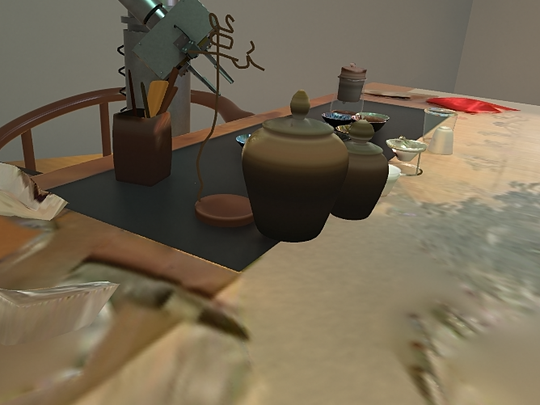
The distance of the glass teapot @ 353,99 from the dark brown utensil holder @ 145,151 is about 74.5cm.
Seen from the camera, point 3,332 lies at a depth of 36.7cm.
Relative to the camera, the glass teapot @ 353,99 sits at a depth of 129.3cm.
Of the yellow-orange utensil @ 156,94 and point 367,93, the camera is farther from point 367,93.
